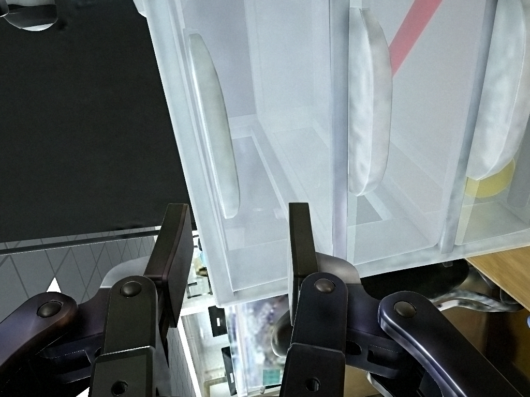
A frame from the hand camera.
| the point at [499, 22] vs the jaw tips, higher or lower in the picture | higher |
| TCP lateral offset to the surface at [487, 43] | 5 inches to the right |
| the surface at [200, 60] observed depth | 7 inches |
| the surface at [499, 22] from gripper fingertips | 7 inches |
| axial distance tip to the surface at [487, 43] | 4 inches |
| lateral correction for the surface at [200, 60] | left |
